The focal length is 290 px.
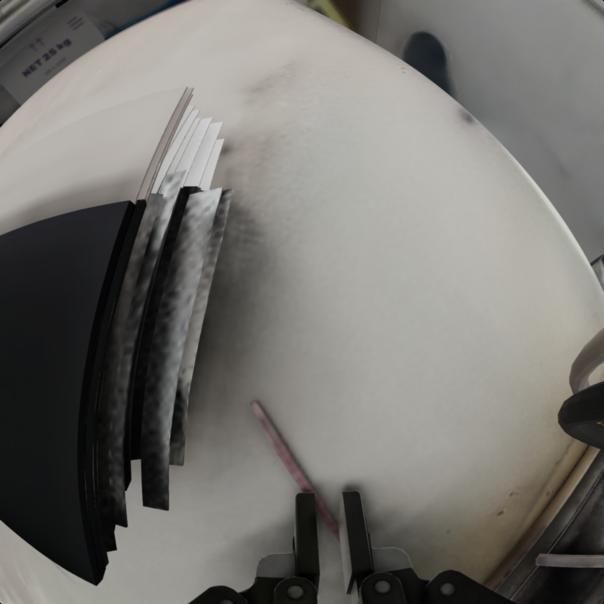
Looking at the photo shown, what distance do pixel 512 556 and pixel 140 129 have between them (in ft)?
0.773

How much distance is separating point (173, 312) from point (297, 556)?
81 millimetres

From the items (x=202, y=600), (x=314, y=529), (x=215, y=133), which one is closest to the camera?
(x=202, y=600)

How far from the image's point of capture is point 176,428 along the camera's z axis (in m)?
0.077

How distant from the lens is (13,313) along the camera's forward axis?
0.045 m

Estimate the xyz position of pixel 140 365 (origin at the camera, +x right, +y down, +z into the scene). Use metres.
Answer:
(-0.048, 0.019, 0.076)

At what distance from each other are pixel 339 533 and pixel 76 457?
103 millimetres

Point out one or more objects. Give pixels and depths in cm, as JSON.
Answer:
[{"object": "thin pink stick", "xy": [283, 450], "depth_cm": 10.2}]

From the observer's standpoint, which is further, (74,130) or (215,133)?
(215,133)

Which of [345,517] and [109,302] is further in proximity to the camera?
[345,517]

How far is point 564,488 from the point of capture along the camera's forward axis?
0.091 m

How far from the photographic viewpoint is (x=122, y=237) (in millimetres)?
49

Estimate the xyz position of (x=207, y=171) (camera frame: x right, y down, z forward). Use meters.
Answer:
(-0.045, -0.063, 0.127)

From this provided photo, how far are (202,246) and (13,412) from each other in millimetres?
64

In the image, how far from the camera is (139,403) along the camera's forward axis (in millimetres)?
74

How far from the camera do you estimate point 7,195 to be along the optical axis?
5.5 centimetres

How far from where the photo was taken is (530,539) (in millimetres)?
84

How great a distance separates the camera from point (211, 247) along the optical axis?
0.088 meters
